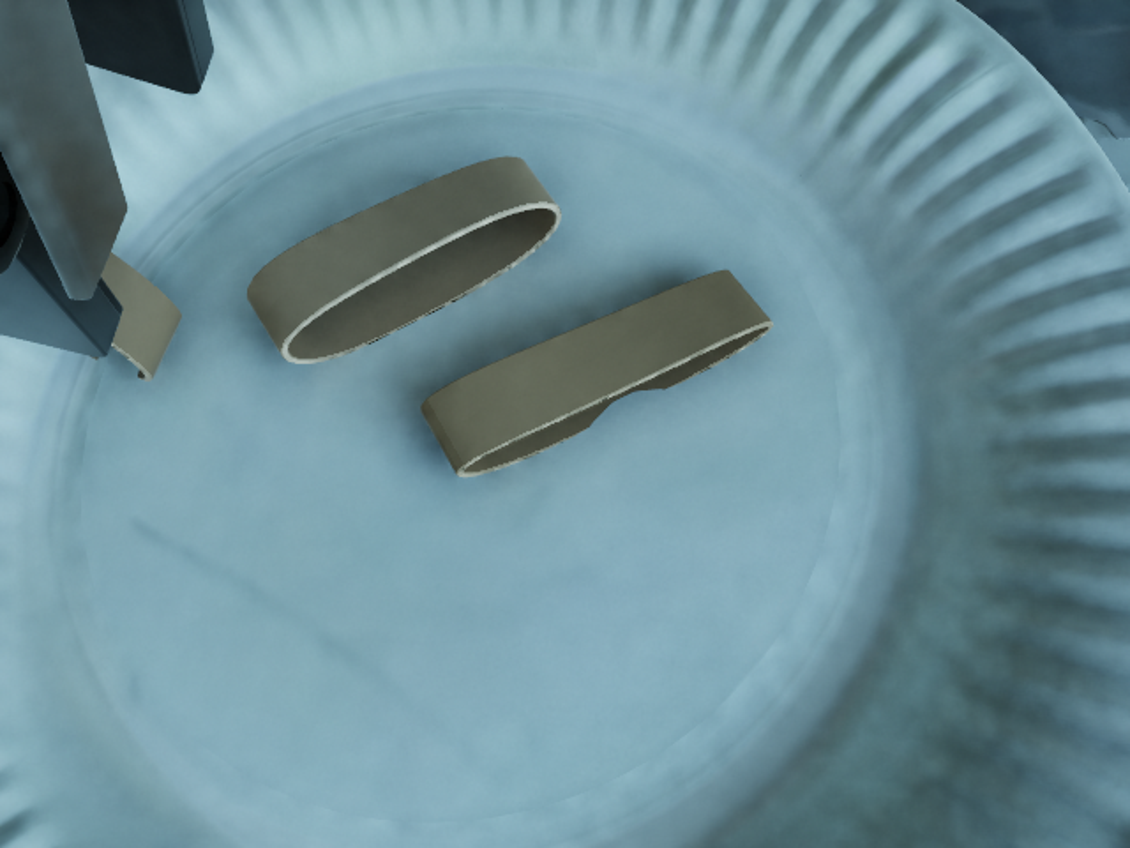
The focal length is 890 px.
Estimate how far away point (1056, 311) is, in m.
0.13
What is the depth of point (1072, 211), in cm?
13.8
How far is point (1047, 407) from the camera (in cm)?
13.0
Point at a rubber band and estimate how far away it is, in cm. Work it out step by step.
Position in the image: (424, 237)
Edges: (265, 327), (545, 187)
Apparent span = √((545 − 265)² + (327 − 187)²) = 313 px
True span ≈ 5.2 cm
Distance = focal length × true span / apparent span = 890 × 5.2 / 313 = 14.8 cm
